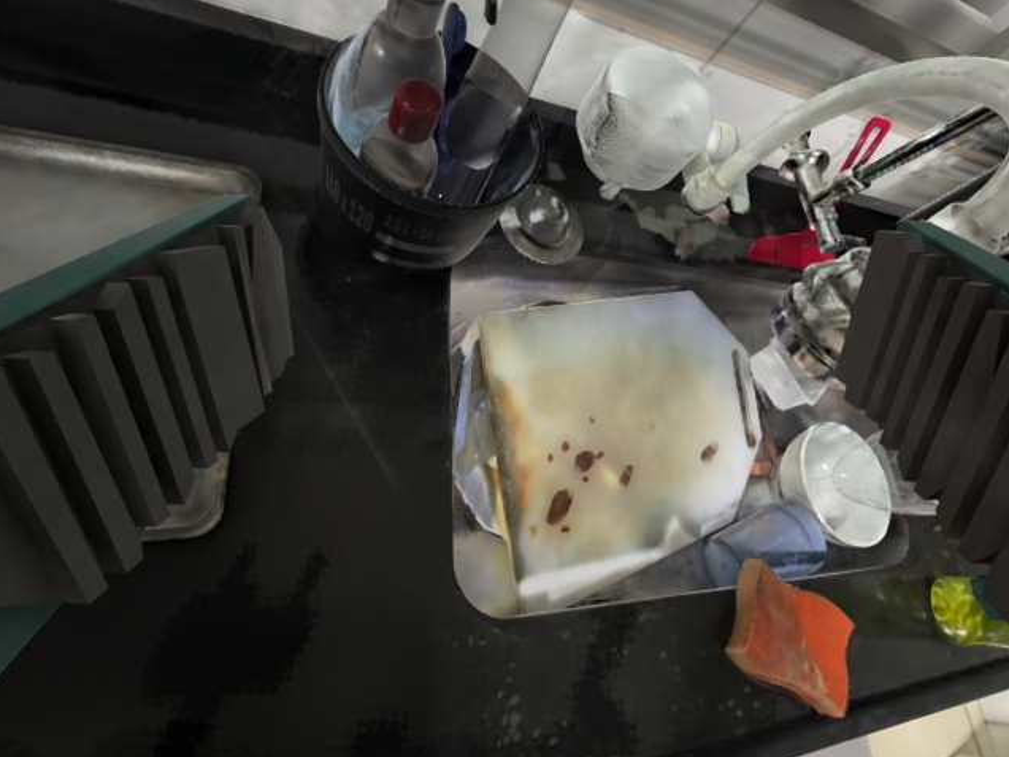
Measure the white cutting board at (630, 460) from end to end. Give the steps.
Real span ≈ 27.6 cm
Edges: (608, 300), (645, 566)
Span in pixels = √((645 - 608)² + (566 - 300)²) = 269 px
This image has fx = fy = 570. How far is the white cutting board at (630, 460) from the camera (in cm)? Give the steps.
Distance = focal length × real span / span in pixels = 570 × 27.6 / 269 = 58.5 cm
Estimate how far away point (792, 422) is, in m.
0.776
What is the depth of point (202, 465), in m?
0.062
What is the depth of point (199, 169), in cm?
42.3
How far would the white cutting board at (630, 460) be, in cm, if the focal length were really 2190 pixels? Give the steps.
Distance = focal length × real span / span in pixels = 2190 × 27.6 / 269 = 224.7 cm
